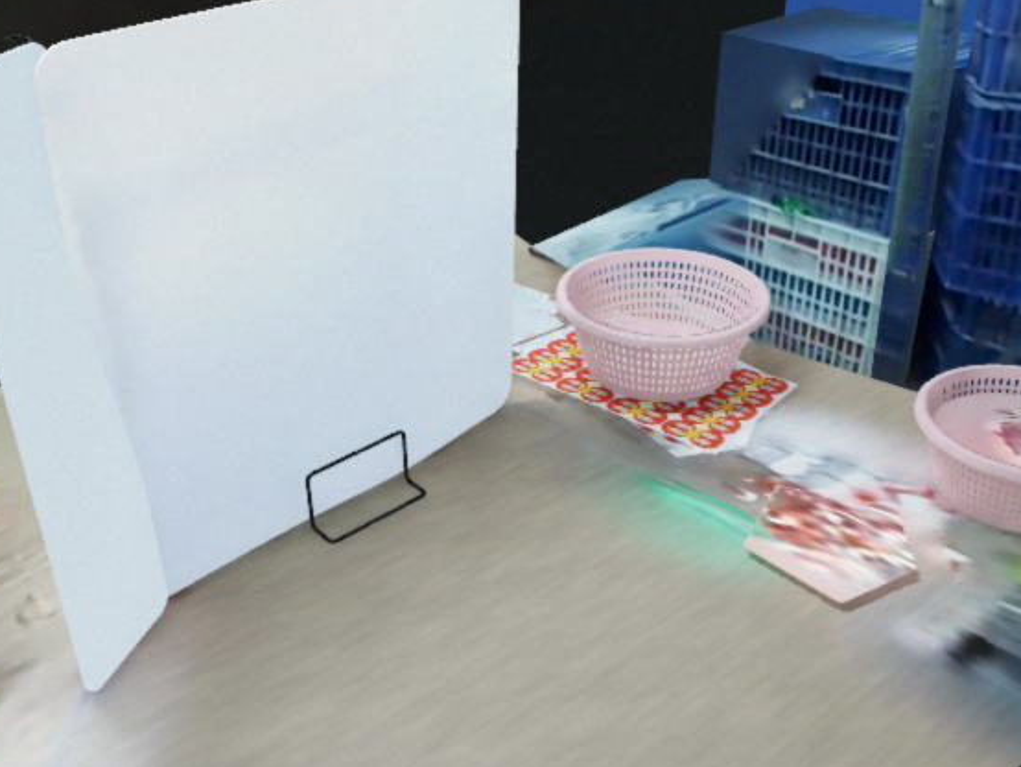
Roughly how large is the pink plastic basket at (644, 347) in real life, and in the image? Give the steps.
Actual size ≈ 25.7 cm
Opposite edges: (573, 324), (762, 324)
Size in the image = 762 − 573 = 189 px
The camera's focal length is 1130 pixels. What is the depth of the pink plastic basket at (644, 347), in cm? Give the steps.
Distance from the camera = focal length × actual size ÷ size in the image = 1130 × 25.7 ÷ 189 = 153.7 cm
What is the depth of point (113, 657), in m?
1.189
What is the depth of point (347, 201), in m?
1.259
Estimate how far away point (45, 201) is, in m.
1.015
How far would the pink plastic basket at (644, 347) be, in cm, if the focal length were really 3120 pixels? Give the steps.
Distance from the camera = focal length × actual size ÷ size in the image = 3120 × 25.7 ÷ 189 = 424.3 cm
